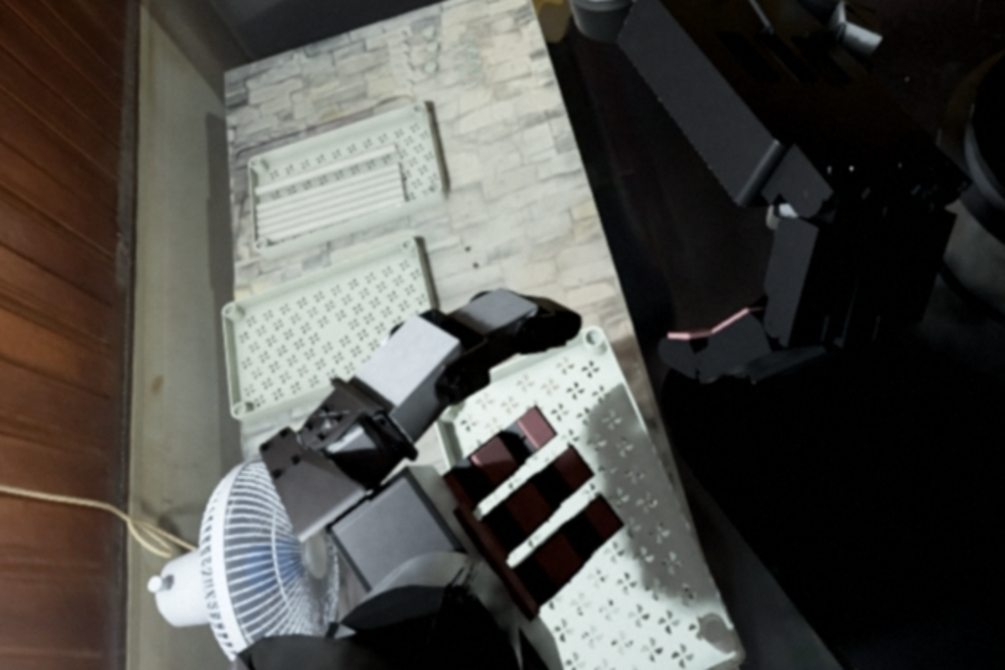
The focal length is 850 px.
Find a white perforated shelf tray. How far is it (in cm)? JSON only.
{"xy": [329, 276], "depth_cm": 109.7}
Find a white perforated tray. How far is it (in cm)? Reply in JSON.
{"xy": [378, 124], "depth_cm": 119.5}
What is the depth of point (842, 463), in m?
1.09
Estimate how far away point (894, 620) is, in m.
0.99
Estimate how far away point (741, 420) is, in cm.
113.7
